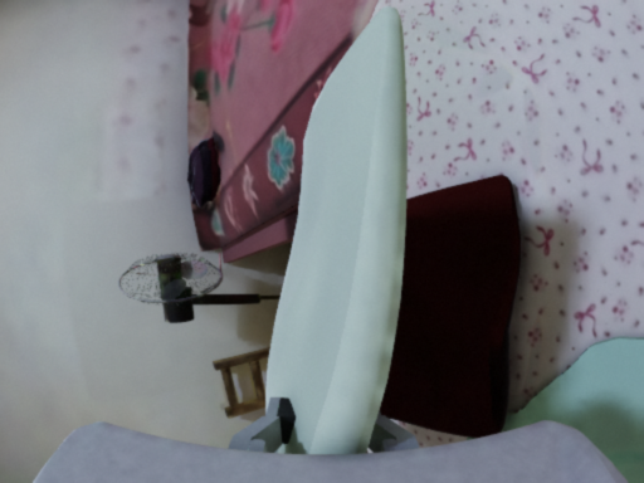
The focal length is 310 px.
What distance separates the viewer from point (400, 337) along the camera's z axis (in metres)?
0.309

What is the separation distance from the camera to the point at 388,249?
92 mm

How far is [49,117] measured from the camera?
1.107 meters

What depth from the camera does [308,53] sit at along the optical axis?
25.29 inches

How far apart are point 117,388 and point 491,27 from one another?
1.736 metres

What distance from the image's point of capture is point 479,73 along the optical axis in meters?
0.259

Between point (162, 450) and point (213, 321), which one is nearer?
point (162, 450)

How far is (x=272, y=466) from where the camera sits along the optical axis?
0.082 m

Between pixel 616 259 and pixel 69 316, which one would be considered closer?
pixel 616 259

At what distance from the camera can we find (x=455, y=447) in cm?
8.6

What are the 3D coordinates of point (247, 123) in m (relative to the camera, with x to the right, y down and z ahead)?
(-0.260, -0.408, 1.008)

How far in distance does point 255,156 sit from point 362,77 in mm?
900

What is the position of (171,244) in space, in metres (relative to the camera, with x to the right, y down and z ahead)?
(-0.743, 0.016, 1.419)

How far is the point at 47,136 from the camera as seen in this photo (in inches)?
43.30

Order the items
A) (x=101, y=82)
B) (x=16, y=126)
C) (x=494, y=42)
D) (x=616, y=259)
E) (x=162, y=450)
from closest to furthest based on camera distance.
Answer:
(x=162, y=450), (x=616, y=259), (x=494, y=42), (x=16, y=126), (x=101, y=82)

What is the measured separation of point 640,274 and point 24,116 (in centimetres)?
214.6

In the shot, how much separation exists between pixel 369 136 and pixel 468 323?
22.4 cm

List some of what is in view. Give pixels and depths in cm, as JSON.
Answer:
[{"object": "wooden chair", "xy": [233, 413], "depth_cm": 134.1}, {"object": "dark crumpled clothes", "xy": [200, 161], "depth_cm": 129.4}]
